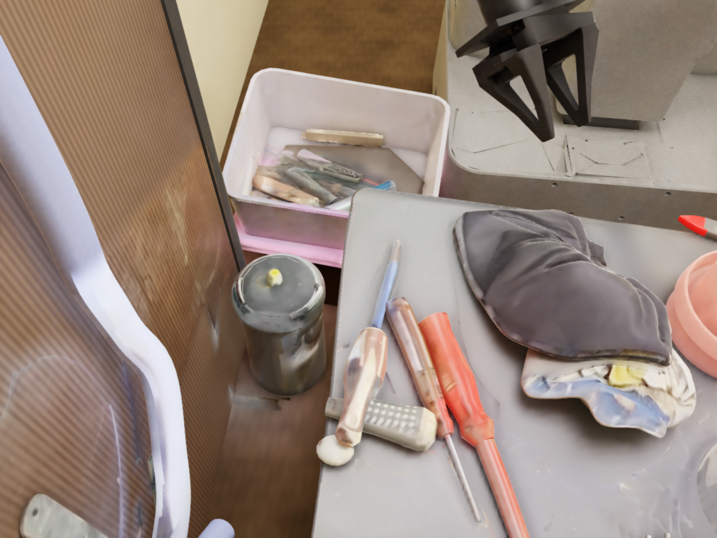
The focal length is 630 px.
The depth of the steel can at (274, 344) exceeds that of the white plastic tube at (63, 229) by eighteen inches.
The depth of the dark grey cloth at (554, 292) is nineteen inches.
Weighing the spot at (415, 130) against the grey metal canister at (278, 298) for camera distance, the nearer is the grey metal canister at (278, 298).
